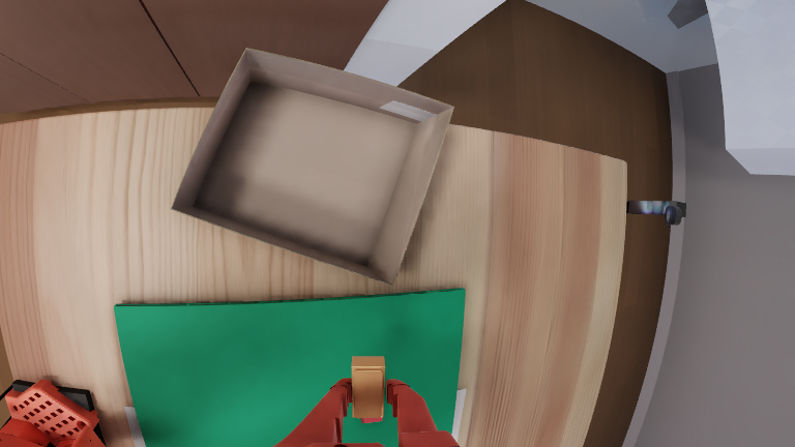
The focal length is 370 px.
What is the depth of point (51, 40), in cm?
36.0
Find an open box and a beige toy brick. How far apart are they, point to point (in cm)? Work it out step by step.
Open box: at (357, 204), depth ~ 24.6 cm
Beige toy brick: at (367, 385), depth ~ 16.5 cm
Gap in the image plane ~ 9.4 cm
Depth gap = 24.6 - 16.5 = 8.1 cm
Total distance = sqrt(gap in the image plane**2 + depth gap**2) = sqrt(9.4**2 + 8.1**2) = 12.4 cm
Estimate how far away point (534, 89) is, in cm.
112.2
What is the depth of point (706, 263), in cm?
123.1
